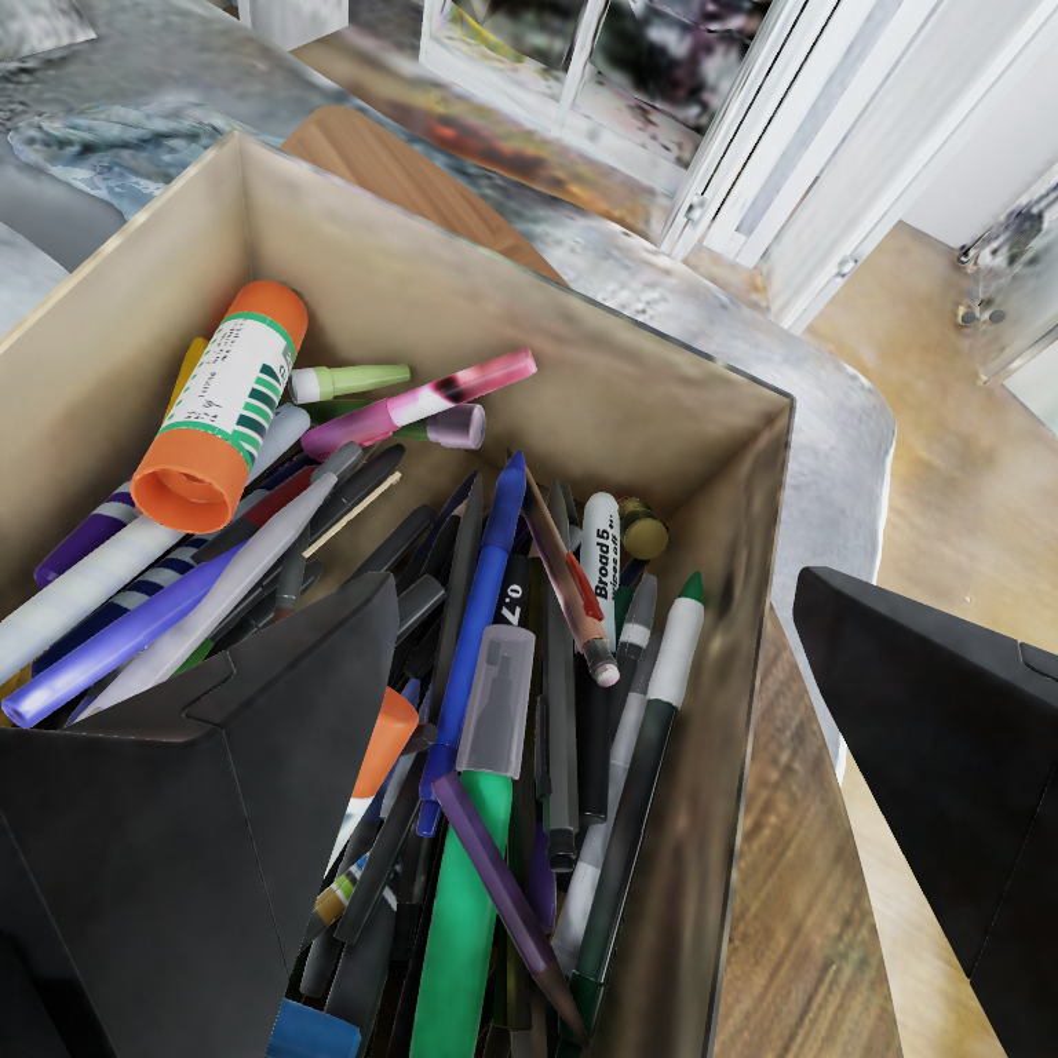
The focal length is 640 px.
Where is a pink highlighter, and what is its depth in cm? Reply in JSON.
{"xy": [452, 391], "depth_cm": 22.6}
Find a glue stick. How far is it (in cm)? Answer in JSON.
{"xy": [252, 357], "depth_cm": 20.2}
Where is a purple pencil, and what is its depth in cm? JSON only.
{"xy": [520, 912], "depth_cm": 15.7}
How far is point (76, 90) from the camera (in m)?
0.998
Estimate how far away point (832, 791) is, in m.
0.270
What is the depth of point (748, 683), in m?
0.163
